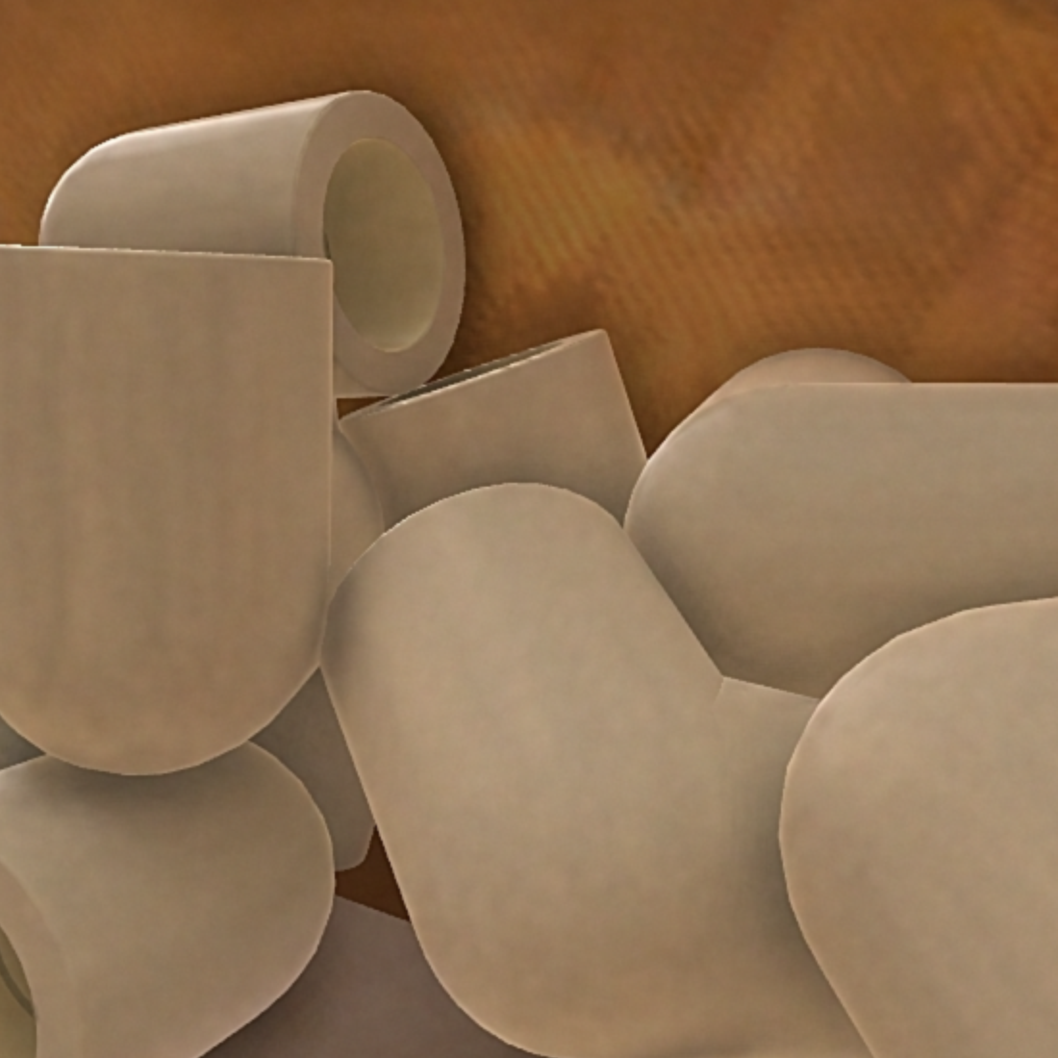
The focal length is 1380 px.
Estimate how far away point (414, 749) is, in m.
0.110
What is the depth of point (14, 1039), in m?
0.131
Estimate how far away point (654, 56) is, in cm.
15.4
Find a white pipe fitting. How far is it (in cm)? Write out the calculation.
Location: (116, 387)
Edge pixels: (155, 250), (179, 768)
Size in the image = √((179 − 155)² + (768 − 250)²) = 519 px
Physical size ≈ 4.4 cm
Distance = focal length × physical size / size in the image = 1380 × 4.4 / 519 = 11.7 cm
